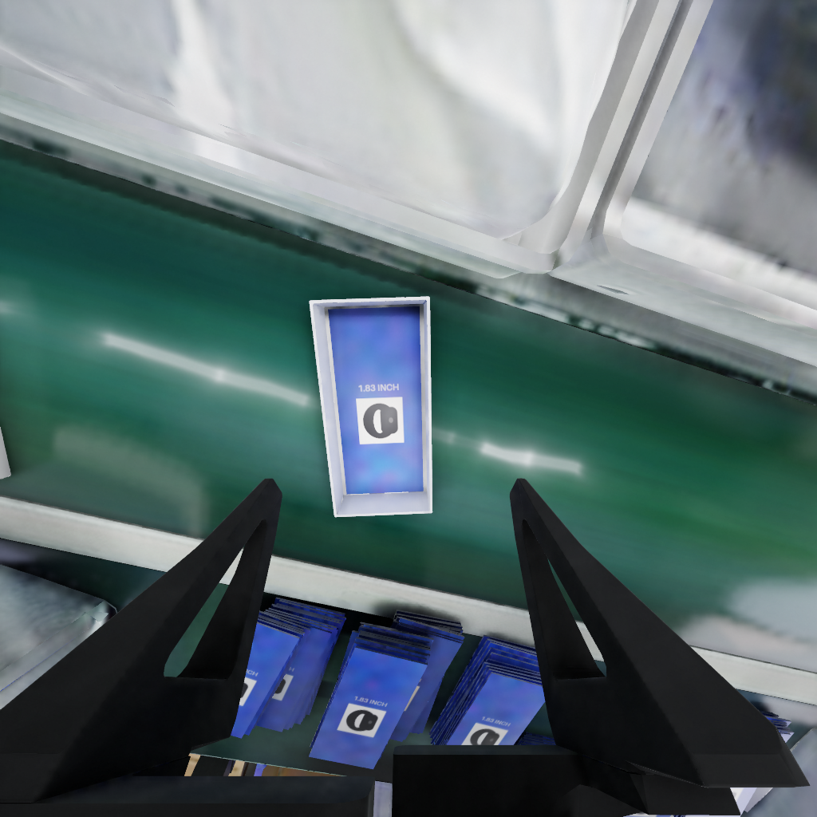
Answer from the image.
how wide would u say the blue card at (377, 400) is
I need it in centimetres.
Somewhere near 5.9 centimetres.
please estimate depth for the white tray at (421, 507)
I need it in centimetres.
Around 20.7 centimetres.
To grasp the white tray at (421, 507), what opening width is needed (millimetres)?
I'd say 70 millimetres.
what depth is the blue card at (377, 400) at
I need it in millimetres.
Maybe 204 millimetres.
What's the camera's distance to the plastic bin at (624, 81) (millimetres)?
Depth: 113 millimetres.
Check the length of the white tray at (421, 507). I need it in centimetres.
15.0 centimetres or so.
